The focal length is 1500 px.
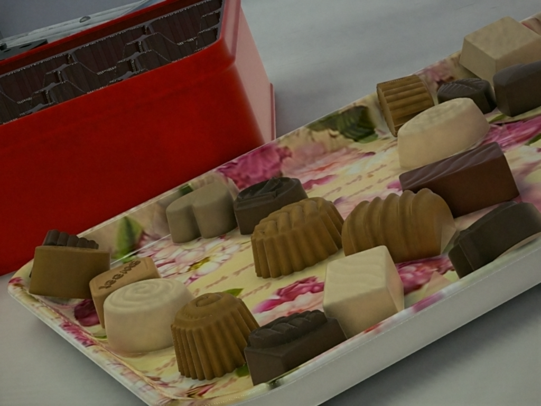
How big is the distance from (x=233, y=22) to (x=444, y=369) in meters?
0.32

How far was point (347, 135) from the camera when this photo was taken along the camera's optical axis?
60.6 centimetres

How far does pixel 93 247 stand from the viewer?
55.1 cm

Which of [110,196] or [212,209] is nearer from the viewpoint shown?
[212,209]

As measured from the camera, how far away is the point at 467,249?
0.41 metres

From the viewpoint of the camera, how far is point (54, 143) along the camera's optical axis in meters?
0.61

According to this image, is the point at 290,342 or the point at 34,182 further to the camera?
the point at 34,182

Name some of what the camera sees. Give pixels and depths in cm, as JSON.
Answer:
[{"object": "dark heart chocolate", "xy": [508, 86], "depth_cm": 56.1}, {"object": "caramel ridged chocolate", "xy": [407, 237], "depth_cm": 45.9}, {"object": "caramel fluted cup chocolate", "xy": [197, 331], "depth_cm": 42.9}, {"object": "brown ridged chocolate", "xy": [303, 233], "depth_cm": 48.9}]

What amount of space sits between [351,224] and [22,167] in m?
0.20

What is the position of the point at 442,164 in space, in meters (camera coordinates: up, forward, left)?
(0.013, 0.491, -0.056)

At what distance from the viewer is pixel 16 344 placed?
538 mm

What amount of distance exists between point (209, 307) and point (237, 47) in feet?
0.80

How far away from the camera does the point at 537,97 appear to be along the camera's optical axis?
563 mm

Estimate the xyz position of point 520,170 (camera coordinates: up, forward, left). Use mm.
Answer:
(11, 505, -84)

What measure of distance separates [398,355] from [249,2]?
68.3cm

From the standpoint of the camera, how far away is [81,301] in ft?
1.78

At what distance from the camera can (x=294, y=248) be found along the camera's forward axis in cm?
48.8

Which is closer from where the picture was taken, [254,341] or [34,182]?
[254,341]
